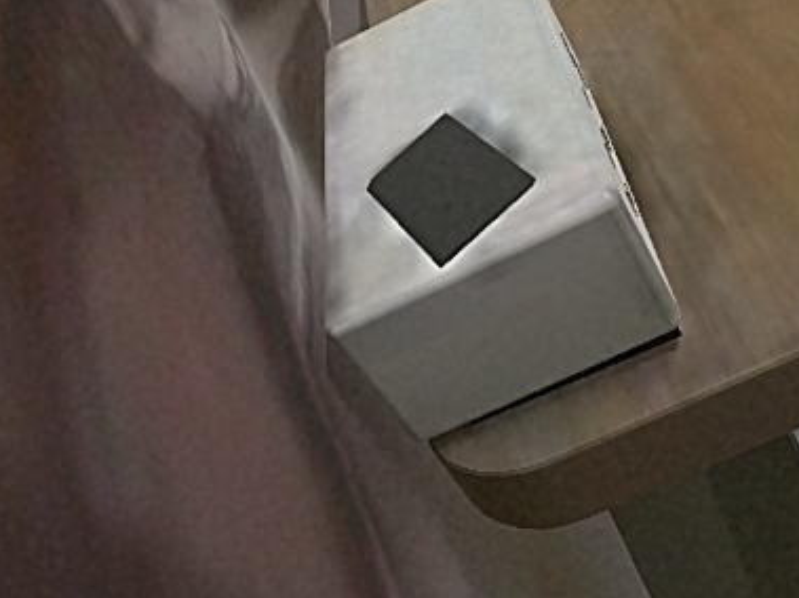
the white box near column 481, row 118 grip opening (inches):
2.9
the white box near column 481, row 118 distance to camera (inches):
10.9
